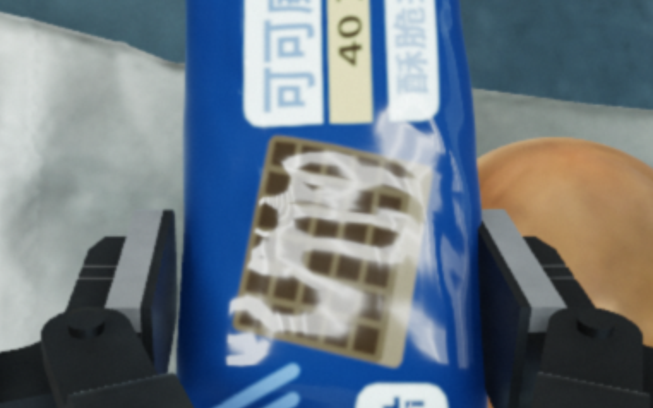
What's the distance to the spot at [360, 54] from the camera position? 15.9 cm
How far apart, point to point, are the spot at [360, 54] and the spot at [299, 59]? 1.1 cm
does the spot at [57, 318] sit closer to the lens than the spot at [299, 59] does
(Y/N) Y
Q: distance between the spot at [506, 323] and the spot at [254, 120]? 5.2 cm
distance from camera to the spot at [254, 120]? 15.8 cm
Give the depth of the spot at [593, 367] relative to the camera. 12.1 cm
